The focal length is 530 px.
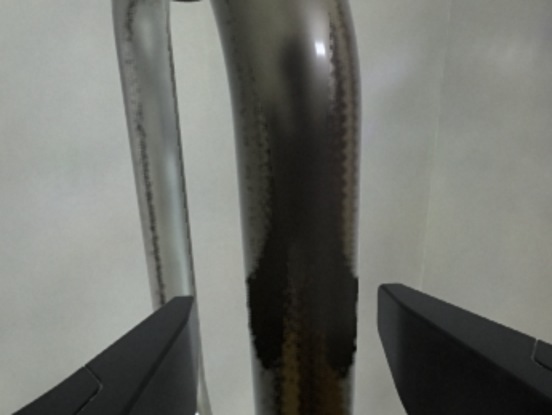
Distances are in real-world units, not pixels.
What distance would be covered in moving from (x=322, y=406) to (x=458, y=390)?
2.3cm

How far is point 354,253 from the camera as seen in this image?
83 mm

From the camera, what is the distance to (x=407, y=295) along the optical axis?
0.323ft

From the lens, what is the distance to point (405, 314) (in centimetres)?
9.2

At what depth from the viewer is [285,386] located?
3.50 inches

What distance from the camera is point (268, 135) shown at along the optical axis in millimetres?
71

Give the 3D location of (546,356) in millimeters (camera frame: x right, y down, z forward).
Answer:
(33, 18, 71)

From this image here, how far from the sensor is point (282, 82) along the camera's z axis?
0.224ft

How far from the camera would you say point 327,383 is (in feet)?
0.29

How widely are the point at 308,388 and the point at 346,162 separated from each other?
0.04m

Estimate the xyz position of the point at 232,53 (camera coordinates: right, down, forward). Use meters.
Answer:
(-0.006, -0.021, 0.071)

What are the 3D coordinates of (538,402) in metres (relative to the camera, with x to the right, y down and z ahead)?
(0.028, 0.021, 0.061)

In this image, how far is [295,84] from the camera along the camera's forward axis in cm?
6.8

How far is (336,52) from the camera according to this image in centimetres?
6.9
